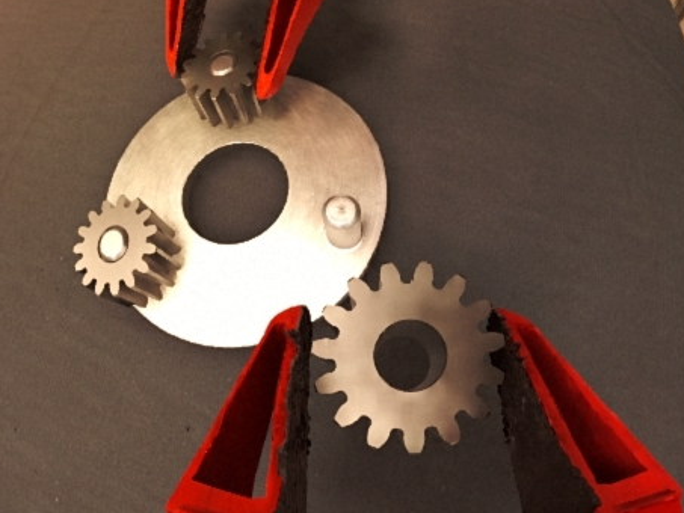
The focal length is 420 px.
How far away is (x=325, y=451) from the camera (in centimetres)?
16.0

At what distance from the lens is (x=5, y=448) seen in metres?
0.161

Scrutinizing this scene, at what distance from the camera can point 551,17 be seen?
22.2 cm

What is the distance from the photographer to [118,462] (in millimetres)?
161

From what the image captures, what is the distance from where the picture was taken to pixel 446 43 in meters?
0.216

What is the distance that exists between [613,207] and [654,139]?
6.3cm

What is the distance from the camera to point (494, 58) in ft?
0.696

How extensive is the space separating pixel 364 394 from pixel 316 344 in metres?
0.014

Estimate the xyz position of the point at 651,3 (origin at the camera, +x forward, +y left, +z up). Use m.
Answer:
(0.230, -0.244, 0.200)

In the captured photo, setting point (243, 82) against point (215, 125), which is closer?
point (243, 82)

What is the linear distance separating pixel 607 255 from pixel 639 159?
0.219ft

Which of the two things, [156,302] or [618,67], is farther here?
[618,67]

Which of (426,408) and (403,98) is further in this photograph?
(403,98)

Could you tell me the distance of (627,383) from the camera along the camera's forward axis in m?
0.159

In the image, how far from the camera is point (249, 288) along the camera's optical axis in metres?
0.172

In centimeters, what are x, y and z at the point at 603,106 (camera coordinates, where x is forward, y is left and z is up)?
(20.1, -15.0, 8.5)

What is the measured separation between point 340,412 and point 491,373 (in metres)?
0.033
